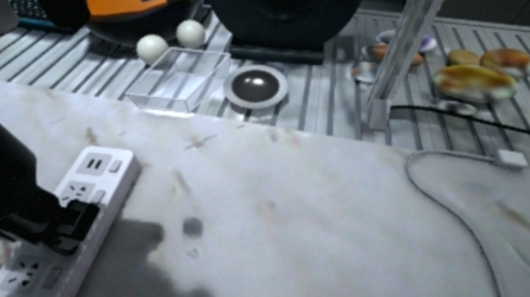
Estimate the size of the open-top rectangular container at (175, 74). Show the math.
Real span ≈ 13.9 cm
Opposite edges: (153, 109), (211, 51)
Apparent span = √((211 − 153)² + (109 − 51)²) = 82 px
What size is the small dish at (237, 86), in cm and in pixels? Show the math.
Real span ≈ 11.0 cm
Opposite edges: (223, 87), (286, 87)
Apparent span = 286 − 223 = 63 px
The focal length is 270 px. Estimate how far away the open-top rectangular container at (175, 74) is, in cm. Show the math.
Distance = focal length × real span ÷ apparent span = 270 × 13.9 ÷ 82 = 45.8 cm
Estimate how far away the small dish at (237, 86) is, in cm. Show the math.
Distance = focal length × real span ÷ apparent span = 270 × 11.0 ÷ 63 = 47.1 cm
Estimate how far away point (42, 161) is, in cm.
38.7
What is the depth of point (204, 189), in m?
0.361
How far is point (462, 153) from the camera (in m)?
0.395
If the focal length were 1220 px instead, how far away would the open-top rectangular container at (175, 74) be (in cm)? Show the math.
Distance = focal length × real span ÷ apparent span = 1220 × 13.9 ÷ 82 = 206.8 cm
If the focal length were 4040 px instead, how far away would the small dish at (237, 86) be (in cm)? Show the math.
Distance = focal length × real span ÷ apparent span = 4040 × 11.0 ÷ 63 = 705.4 cm
